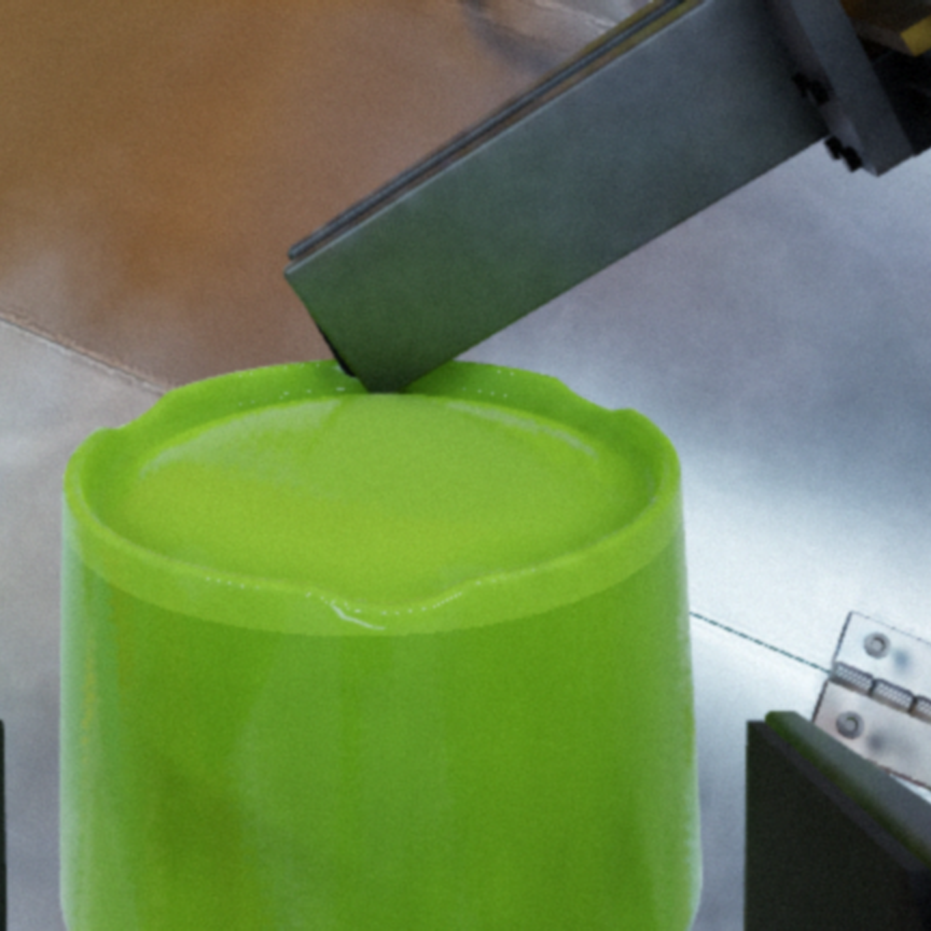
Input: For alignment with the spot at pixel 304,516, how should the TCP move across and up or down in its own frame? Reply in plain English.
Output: Go 10 mm to the left and 36 mm up.
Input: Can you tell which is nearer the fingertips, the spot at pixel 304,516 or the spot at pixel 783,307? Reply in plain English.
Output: I'd say the spot at pixel 304,516.
